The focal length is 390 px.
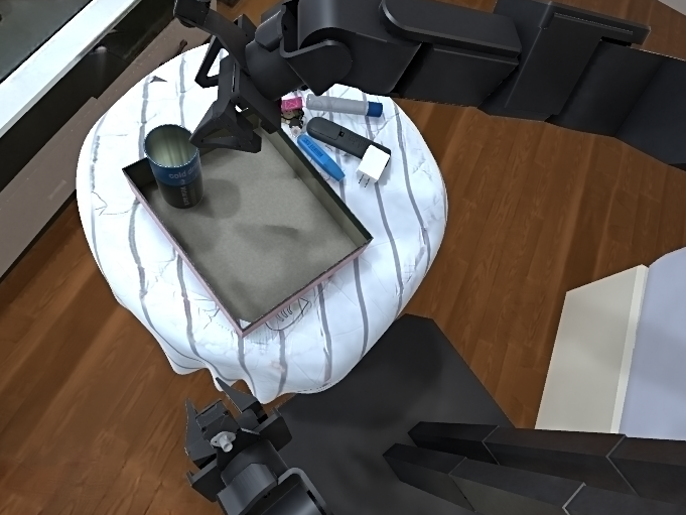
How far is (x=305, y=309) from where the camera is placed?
0.58 metres

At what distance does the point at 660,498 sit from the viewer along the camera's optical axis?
0.47m

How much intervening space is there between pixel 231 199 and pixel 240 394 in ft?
1.10

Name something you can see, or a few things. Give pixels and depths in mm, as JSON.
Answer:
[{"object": "dark grey rounded slab", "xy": [345, 138], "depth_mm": 699}, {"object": "clear plastic tube", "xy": [322, 100], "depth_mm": 710}]

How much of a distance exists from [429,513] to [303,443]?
379mm

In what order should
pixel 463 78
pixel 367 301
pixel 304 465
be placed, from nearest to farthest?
pixel 463 78, pixel 367 301, pixel 304 465

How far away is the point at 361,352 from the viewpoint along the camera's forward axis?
604mm

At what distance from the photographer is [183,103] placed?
0.66 metres

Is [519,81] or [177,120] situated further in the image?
[177,120]

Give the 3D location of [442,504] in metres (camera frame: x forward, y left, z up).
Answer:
(1.003, -0.261, -0.661)

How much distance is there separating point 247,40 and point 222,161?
0.27m

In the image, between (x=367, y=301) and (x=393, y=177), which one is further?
(x=393, y=177)

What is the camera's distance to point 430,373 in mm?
1134

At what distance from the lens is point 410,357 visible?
113.7cm

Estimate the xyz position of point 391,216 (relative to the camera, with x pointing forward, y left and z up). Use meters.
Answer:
(0.686, -0.079, 0.067)

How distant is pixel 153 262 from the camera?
1.807ft

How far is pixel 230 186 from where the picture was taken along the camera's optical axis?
0.63 m
